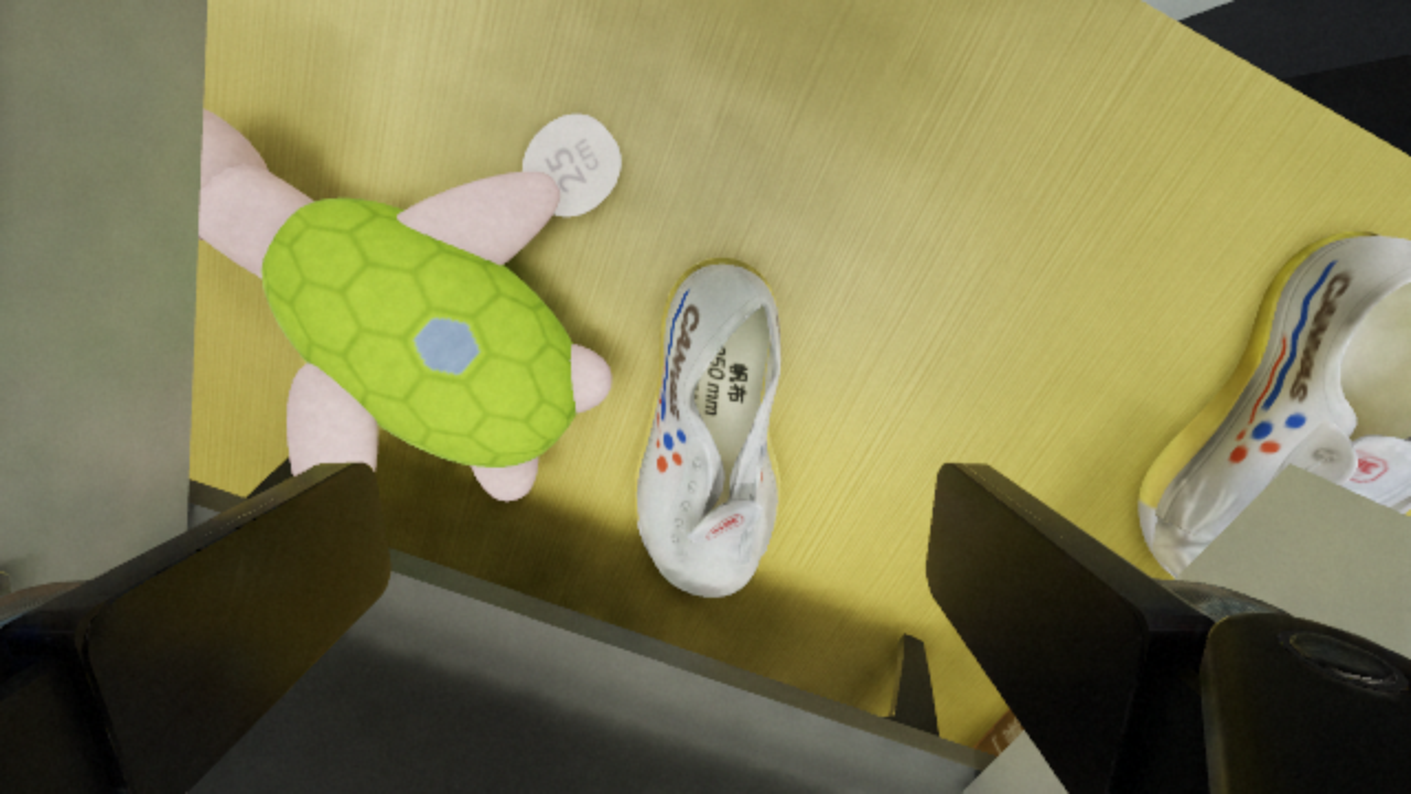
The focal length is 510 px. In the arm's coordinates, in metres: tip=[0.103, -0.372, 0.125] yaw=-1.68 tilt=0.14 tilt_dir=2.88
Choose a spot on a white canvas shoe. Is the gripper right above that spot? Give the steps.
White canvas shoe: at (677, 506)
Spot straight below the gripper: (700, 283)
Error right in the picture ~ -0.014 m
Error up in the picture ~ -0.136 m
Picture right, in the arm's axes = (cos(yaw), sin(yaw)) = (cos(-1.68), sin(-1.68)) = (-0.109, -0.994)
Picture up, in the arm's axes = (-sin(yaw), cos(yaw)) = (0.994, -0.109)
Move = error right * picture right + error up * picture up = -0.014 * (-0.109, -0.994) + (-0.136) * (0.994, -0.109) = (-0.134, 0.029) m
New position = tip + move = (0.103, -0.372) + (-0.134, 0.029) = (-0.031, -0.343) m
Distance to move = sqrt((-0.134)**2 + 0.029**2) = 0.137 m
Lined up (within 0.02 m)? 0.137 >= 0.02, so no
